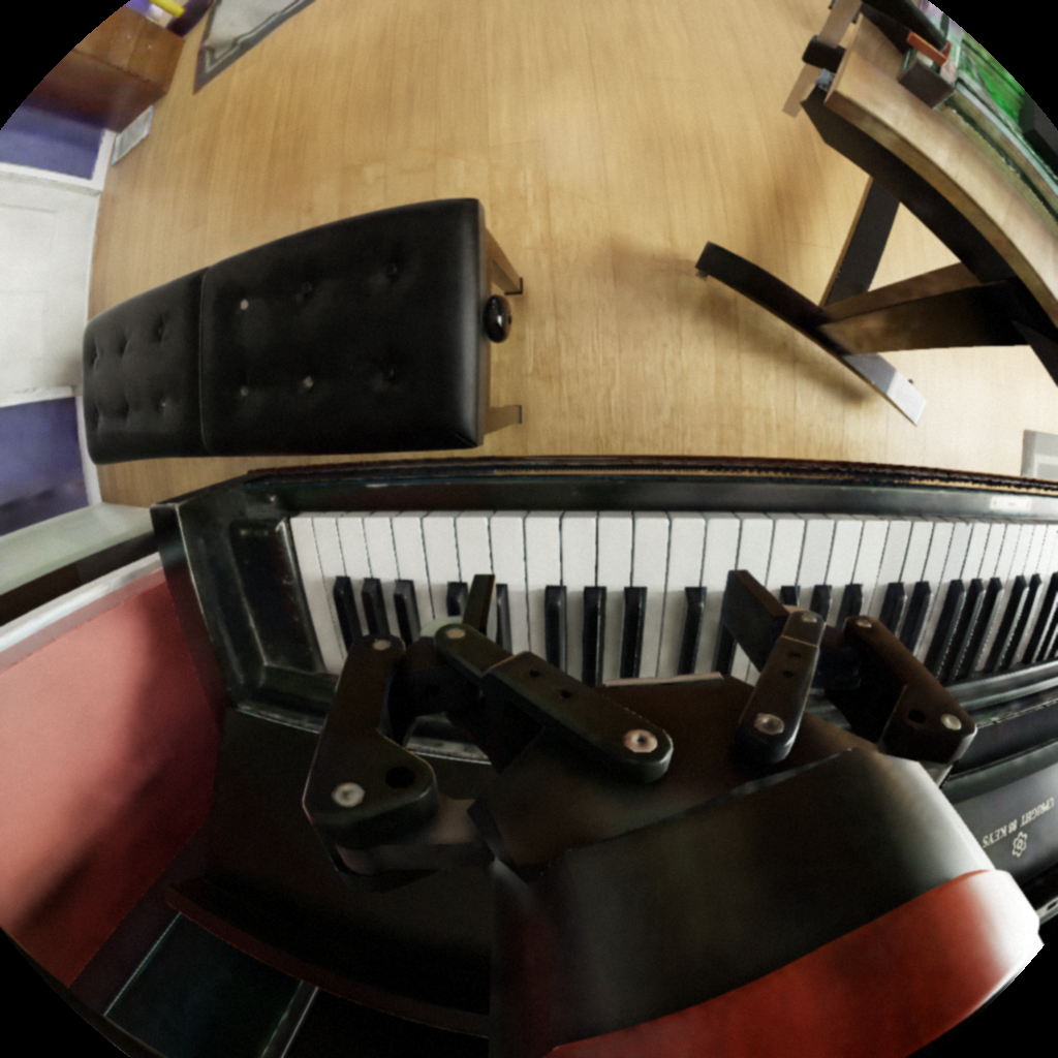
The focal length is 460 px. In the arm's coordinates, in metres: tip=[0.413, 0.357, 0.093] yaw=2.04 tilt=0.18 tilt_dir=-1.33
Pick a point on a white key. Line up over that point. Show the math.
White key: pixel (351, 524)
Spot straight below the gripper: (607, 504)
Offset right in the image ~ -0.182 m
Offset up in the image ~ -0.018 m
Image right, in the arm's axes = (cos(yaw), sin(yaw)) = (cos(2.04), sin(2.04)) = (-0.452, 0.892)
Image up, in the arm's axes = (-sin(yaw), cos(yaw)) = (-0.892, -0.452)
Move = offset right * image right + offset up * image up = -0.182 * (-0.452, 0.892) + (-0.018) * (-0.892, -0.452) = (0.098, -0.154) m
New position = tip + move = (0.413, 0.357) + (0.098, -0.154) = (0.511, 0.203) m
Distance to move = sqrt(0.098**2 + (-0.154)**2) = 0.183 m
Already lined up (within 0.02 m)? 0.183 >= 0.02, so no
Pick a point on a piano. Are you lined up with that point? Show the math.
Piano: pixel (253, 642)
Spot straight below the gripper: (607, 504)
Offset right in the image ~ -0.306 m
Offset up in the image ~ -0.134 m
Image right, in the arm's axes = (cos(yaw), sin(yaw)) = (cos(2.04), sin(2.04)) = (-0.452, 0.892)
Image up, in the arm's axes = (-sin(yaw), cos(yaw)) = (-0.892, -0.452)
Move = offset right * image right + offset up * image up = -0.306 * (-0.452, 0.892) + (-0.134) * (-0.892, -0.452) = (0.258, -0.212) m
New position = tip + move = (0.413, 0.357) + (0.258, -0.212) = (0.671, 0.145) m
Distance to move = sqrt(0.258**2 + (-0.212)**2) = 0.334 m
Lined up (within 0.02 m)? 0.334 >= 0.02, so no
